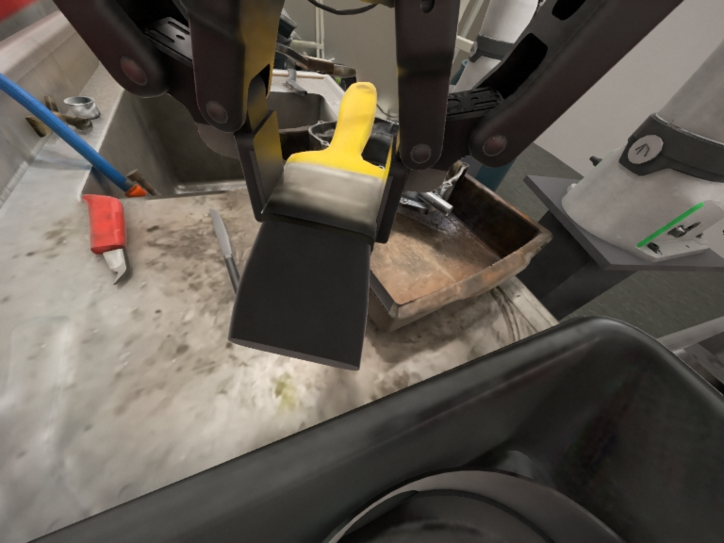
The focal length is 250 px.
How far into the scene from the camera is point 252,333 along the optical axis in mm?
71

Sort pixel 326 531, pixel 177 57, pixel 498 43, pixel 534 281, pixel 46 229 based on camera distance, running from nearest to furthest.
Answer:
pixel 177 57 → pixel 326 531 → pixel 46 229 → pixel 534 281 → pixel 498 43

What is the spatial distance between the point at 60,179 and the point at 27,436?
37.7 centimetres

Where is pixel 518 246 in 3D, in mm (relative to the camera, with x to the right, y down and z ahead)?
(234, -37, 371)

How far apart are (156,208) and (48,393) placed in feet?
0.828

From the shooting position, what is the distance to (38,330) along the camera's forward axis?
0.793 ft

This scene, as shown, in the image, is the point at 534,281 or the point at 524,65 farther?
the point at 534,281

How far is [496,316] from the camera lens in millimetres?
334

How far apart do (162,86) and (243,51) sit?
2.6cm

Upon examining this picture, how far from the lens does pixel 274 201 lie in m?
0.095

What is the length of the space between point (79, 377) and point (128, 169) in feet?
1.611

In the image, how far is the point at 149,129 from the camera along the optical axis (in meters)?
0.688

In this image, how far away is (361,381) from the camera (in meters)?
0.256

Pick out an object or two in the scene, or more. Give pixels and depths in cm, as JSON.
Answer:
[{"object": "red utility knife", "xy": [102, 213], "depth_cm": 32.7}, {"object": "blue hose", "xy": [70, 137], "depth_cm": 37.4}, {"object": "silver metallic cylinder", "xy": [90, 108], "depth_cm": 48.4}, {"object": "yellow paint brush", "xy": [316, 305], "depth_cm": 7.4}, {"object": "long thin knife", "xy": [228, 260], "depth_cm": 31.7}]

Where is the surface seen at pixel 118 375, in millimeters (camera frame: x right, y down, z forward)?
(-222, 95, 228)

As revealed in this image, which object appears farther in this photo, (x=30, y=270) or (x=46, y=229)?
(x=46, y=229)

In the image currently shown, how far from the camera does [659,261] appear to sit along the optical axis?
36.2cm

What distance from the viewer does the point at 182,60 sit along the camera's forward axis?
64mm
